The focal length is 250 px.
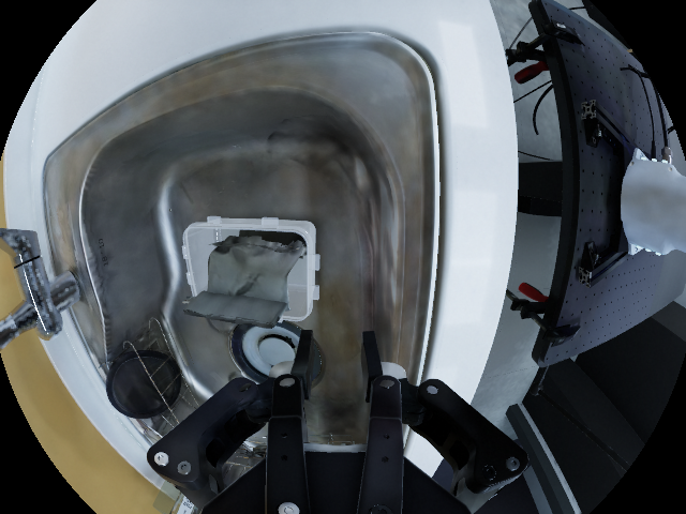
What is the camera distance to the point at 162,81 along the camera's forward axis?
4.81 inches

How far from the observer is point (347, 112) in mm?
146

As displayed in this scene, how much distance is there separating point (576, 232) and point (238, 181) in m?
0.513

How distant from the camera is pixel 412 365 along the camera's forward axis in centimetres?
18.7

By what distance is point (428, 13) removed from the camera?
10.0 cm

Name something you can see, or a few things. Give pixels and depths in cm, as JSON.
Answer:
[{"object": "silver faucet", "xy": [68, 286], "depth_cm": 17.0}]

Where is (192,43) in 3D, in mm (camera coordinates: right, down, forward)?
(-114, -161, 109)

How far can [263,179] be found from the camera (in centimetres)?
32.5

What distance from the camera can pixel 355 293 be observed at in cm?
36.5

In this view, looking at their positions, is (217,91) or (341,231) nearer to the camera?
(217,91)

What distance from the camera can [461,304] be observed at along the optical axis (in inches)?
6.24

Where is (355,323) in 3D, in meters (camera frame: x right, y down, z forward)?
(0.020, 0.107, 0.381)

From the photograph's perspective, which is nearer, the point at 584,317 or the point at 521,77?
the point at 584,317

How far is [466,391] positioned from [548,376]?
5.545ft

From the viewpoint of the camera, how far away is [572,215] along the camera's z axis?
25.0cm

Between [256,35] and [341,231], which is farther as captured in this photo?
[341,231]

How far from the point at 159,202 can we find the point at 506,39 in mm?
1550

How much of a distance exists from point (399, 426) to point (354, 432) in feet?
1.765
